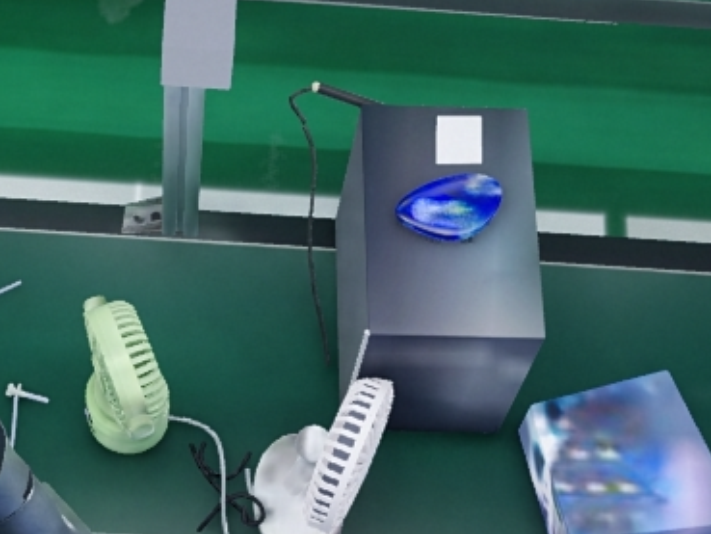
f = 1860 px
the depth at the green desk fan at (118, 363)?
6.0 feet.
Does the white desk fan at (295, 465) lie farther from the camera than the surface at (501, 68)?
No.
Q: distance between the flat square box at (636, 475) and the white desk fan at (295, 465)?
1.2 feet.
